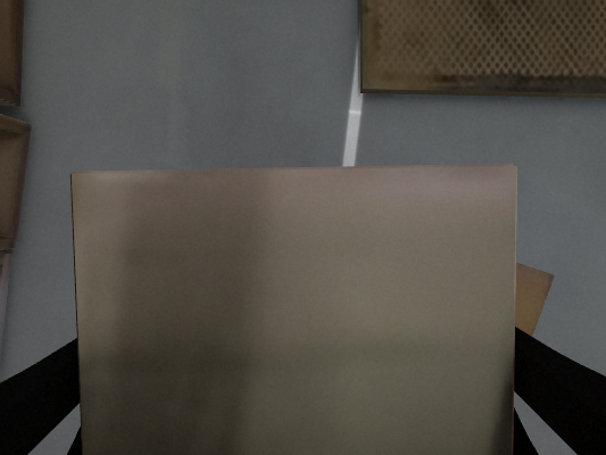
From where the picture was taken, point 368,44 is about 10 inches away.
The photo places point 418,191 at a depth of 3 inches.
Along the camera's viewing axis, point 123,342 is 3 inches out.
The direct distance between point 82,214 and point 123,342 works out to 1 inch.
